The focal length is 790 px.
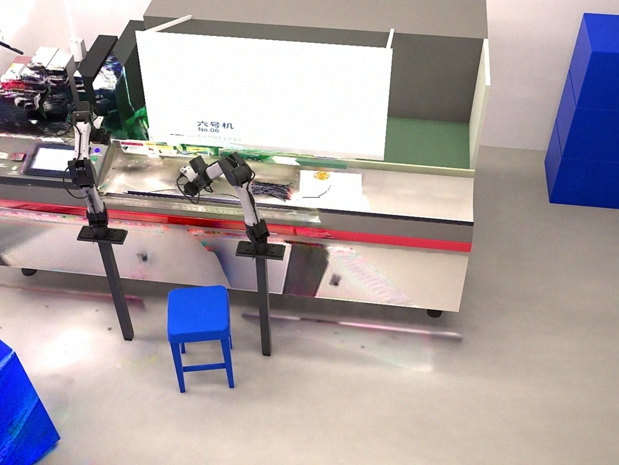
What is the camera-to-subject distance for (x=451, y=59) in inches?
149.23

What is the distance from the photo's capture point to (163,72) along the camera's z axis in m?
3.252

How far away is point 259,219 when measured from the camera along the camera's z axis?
3350 millimetres

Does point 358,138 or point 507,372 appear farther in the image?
point 507,372

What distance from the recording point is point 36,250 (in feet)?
13.159

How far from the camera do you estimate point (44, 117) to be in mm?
4074

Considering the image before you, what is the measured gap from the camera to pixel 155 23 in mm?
3873

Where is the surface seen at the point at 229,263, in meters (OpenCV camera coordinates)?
(-0.393, 0.154, 3.885)

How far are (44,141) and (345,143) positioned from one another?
5.073 feet

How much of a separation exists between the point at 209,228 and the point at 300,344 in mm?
774

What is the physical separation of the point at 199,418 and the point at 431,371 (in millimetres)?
1150

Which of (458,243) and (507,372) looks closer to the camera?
(458,243)

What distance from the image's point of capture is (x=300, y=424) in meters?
3.675

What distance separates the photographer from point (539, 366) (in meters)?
3.908

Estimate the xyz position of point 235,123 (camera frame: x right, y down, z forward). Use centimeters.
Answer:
(-31.6, -46.4, 336.4)

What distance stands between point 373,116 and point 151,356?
1.685 m

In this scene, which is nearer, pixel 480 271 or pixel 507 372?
pixel 507 372
